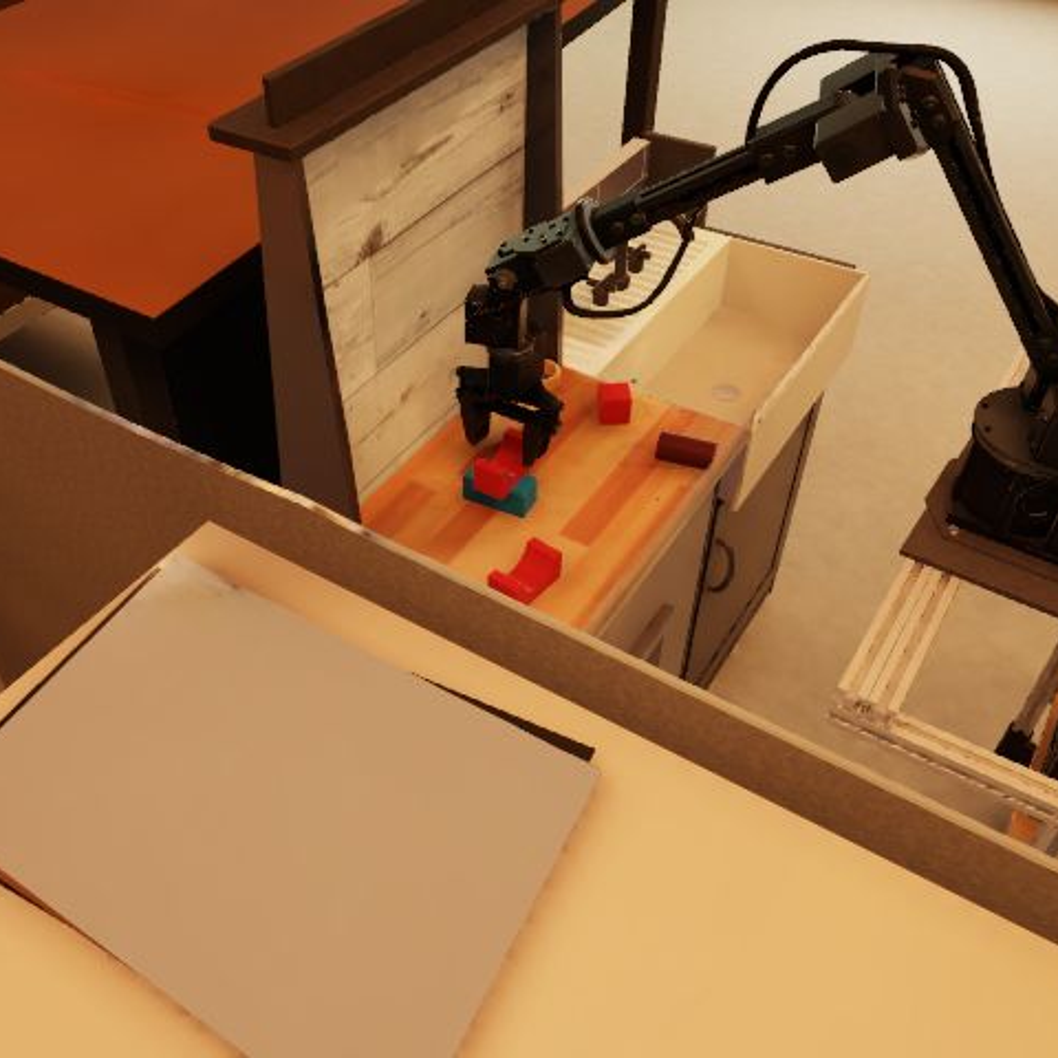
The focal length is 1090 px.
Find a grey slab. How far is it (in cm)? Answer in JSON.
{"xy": [245, 882], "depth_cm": 52.3}
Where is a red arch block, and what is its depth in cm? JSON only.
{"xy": [501, 479], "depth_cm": 92.3}
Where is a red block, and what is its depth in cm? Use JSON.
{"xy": [545, 558], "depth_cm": 89.1}
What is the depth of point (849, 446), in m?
1.851
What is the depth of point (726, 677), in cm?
150.3
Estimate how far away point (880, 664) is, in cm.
74.8
